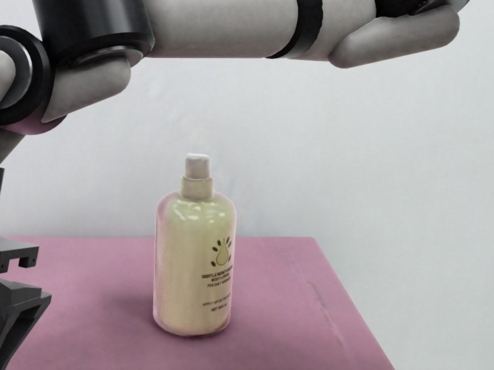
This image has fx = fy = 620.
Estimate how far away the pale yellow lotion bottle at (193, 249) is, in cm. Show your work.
Actual span ≈ 18.0 cm
Endpoints: (188, 336), (199, 154)
Span in pixels = √((199 - 188)² + (336 - 154)²) = 182 px
Distance from the camera = focal length × actual span / span in pixels = 620 × 18.0 / 182 = 61.3 cm
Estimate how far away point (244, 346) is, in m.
0.604
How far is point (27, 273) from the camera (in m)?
0.744
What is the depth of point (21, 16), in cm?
78.0
